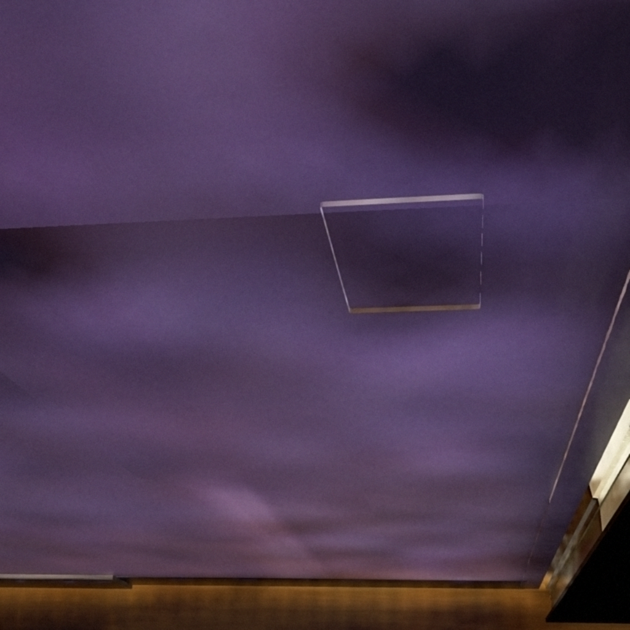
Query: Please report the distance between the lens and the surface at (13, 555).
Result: 139.4cm.
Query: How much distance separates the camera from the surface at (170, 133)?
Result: 38.6cm.
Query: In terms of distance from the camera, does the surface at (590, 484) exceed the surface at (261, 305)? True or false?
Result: True.
